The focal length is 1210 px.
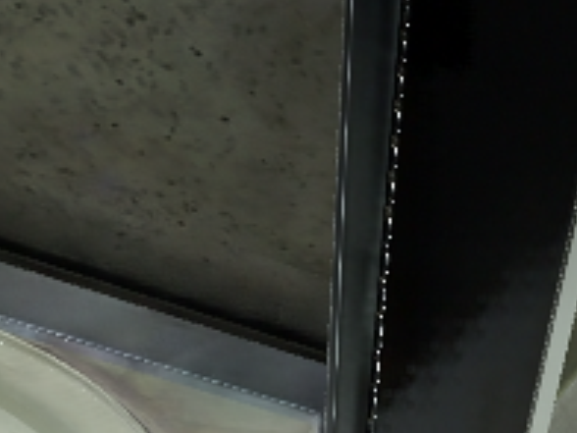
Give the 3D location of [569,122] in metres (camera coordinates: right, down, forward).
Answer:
(0.032, -0.011, 0.135)

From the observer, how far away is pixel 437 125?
137mm

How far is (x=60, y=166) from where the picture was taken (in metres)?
0.51

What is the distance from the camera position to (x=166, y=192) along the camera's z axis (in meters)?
0.52

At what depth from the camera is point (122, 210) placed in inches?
20.66

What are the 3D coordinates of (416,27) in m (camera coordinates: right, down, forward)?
(0.014, -0.020, 0.129)

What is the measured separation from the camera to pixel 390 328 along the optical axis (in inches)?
6.27

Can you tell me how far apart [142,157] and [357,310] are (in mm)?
355

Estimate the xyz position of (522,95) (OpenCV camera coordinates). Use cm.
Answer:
(2.6, -1.3, 13.3)

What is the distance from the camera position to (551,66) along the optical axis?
0.13 metres

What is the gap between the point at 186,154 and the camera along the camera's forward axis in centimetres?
50.2

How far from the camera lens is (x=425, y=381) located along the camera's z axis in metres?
0.17

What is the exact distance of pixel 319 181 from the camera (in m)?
0.50
